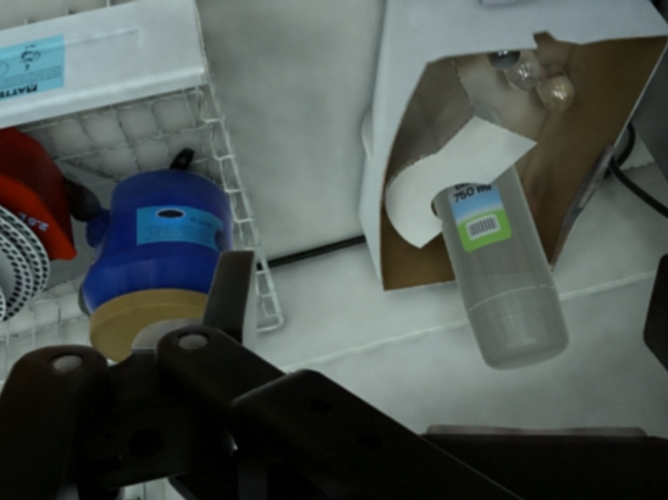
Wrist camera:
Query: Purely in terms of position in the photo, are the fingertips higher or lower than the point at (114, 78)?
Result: lower
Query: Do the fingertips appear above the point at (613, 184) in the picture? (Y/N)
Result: N
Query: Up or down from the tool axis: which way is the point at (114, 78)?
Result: down
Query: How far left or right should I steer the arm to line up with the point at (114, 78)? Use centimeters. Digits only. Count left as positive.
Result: +17.0
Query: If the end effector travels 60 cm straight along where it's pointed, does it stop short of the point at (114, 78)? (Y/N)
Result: N
